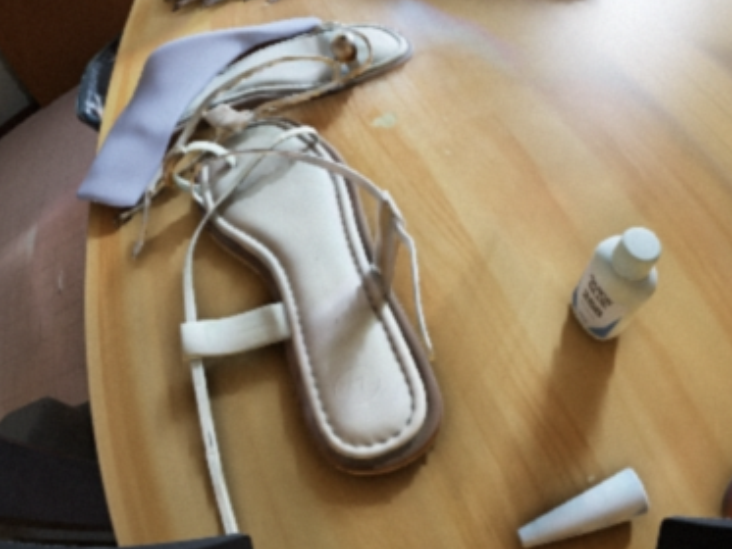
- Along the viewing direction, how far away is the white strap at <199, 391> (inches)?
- 8.3 in
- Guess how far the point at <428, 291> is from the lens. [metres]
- 0.227 m
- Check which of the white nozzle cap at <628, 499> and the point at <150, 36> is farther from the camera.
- the point at <150, 36>
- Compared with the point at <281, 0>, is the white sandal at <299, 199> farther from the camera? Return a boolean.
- false
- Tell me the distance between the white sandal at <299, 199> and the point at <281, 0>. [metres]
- 0.311 m
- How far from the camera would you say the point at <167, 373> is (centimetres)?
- 23.3 cm
